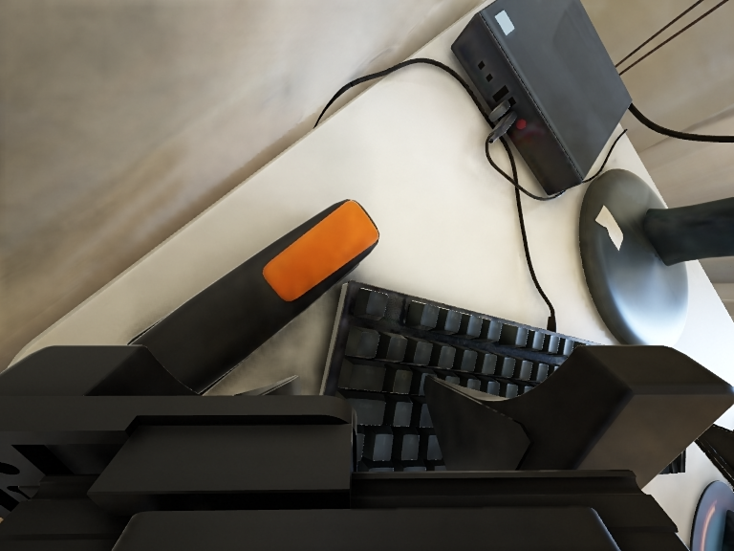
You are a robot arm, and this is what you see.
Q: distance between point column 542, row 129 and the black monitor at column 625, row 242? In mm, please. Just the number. 192
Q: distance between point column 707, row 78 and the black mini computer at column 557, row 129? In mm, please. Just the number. 779
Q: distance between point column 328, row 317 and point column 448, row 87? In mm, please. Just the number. 240
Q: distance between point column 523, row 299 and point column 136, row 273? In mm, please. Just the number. 302
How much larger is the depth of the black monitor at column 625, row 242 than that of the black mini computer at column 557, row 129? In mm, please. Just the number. 68
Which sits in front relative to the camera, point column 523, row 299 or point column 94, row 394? point column 94, row 394
